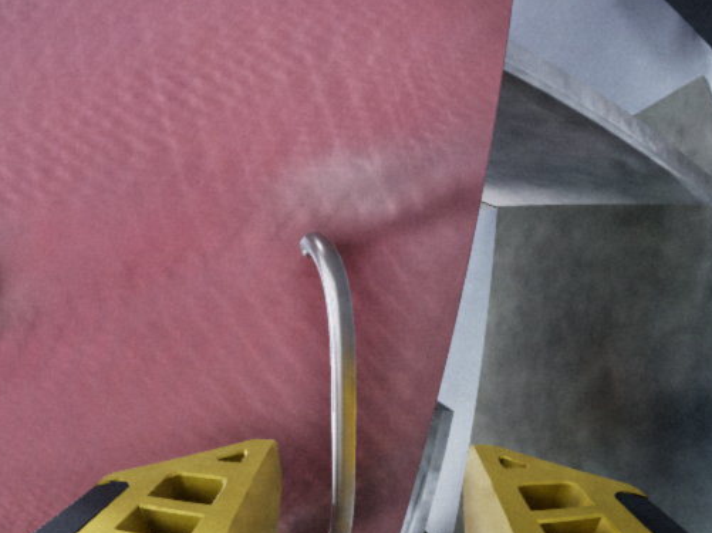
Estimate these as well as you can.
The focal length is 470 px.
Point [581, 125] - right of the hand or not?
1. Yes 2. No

1. Yes

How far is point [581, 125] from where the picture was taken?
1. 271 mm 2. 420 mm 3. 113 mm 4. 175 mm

2. 420 mm

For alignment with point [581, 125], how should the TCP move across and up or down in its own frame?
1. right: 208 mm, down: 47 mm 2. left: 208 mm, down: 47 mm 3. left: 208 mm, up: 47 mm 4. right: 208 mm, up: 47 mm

4. right: 208 mm, up: 47 mm

